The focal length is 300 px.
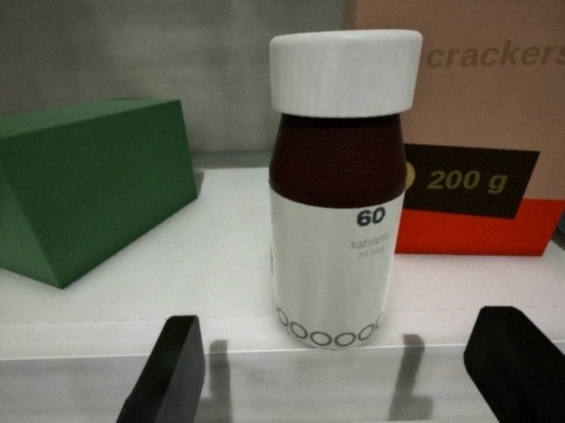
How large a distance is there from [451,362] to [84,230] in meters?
0.193

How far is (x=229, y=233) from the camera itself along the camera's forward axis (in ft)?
0.669

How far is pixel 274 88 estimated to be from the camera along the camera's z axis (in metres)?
0.091

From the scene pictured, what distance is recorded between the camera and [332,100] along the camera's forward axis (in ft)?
0.258

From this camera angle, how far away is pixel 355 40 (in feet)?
0.235

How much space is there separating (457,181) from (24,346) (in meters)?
0.215

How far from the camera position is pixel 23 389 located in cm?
13.2

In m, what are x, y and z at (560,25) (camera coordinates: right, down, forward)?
(0.112, -0.075, 0.120)

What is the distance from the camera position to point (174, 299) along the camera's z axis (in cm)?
15.0

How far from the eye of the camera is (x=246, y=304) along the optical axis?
0.479 ft

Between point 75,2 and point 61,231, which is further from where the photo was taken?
point 75,2

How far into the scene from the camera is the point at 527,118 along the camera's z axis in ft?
0.450

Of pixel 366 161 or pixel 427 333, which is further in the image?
pixel 427 333

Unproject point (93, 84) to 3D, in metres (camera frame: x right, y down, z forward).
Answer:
(-0.215, -0.145, 0.340)

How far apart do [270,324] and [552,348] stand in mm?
98

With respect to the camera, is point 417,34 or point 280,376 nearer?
point 417,34

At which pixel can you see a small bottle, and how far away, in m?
(324, 222), 0.093 m

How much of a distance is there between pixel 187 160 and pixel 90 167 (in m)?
0.080
